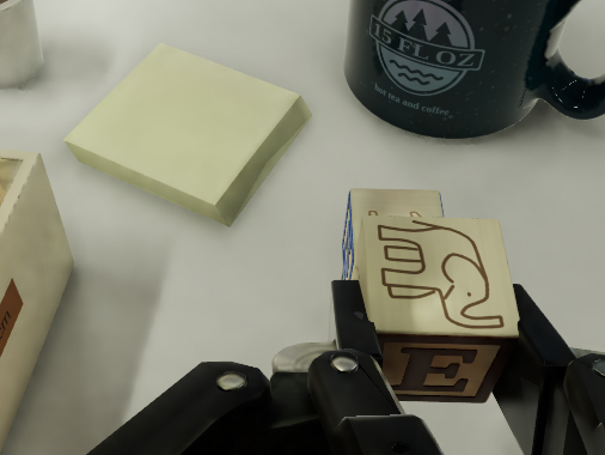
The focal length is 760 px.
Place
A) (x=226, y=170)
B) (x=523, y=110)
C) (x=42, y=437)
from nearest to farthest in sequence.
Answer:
1. (x=42, y=437)
2. (x=226, y=170)
3. (x=523, y=110)

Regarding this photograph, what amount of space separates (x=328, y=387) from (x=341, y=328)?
0.028 m

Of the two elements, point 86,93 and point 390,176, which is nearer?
point 390,176

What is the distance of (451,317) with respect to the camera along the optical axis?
0.486 feet

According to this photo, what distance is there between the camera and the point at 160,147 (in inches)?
12.77

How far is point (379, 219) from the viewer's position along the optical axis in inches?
6.39

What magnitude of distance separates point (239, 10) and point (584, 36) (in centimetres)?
18.0

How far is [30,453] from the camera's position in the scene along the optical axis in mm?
247

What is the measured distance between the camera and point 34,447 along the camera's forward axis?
24.8 cm

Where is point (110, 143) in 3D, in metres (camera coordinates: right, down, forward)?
(-0.082, -0.036, 0.325)

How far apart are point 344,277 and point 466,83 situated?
11.3 cm

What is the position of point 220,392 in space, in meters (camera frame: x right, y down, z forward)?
(-0.012, 0.025, 0.115)

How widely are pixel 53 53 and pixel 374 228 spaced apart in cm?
27.2

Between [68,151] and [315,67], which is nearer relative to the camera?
[68,151]

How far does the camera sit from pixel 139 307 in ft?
0.934

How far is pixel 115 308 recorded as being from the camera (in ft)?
0.931

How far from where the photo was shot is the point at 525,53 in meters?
0.314
